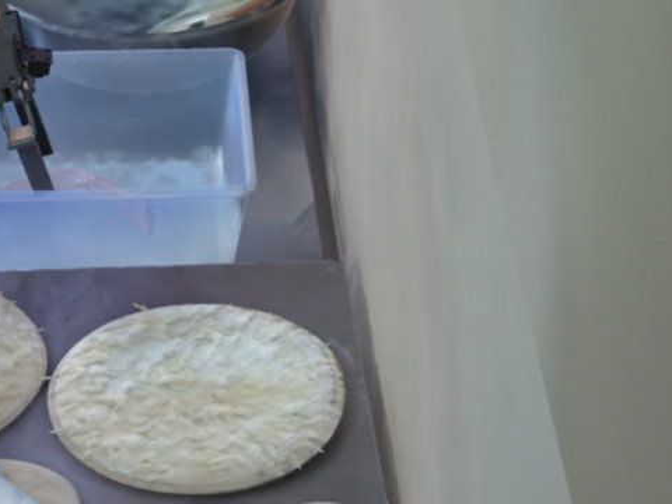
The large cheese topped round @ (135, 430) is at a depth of 3.2 m.
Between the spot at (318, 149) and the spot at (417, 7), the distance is 1.0 m.
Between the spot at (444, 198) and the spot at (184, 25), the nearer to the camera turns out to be the spot at (444, 198).
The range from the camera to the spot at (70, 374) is 3.3 m.
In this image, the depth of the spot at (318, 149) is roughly 4.0 m.
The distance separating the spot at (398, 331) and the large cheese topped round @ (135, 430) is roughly 0.3 m.
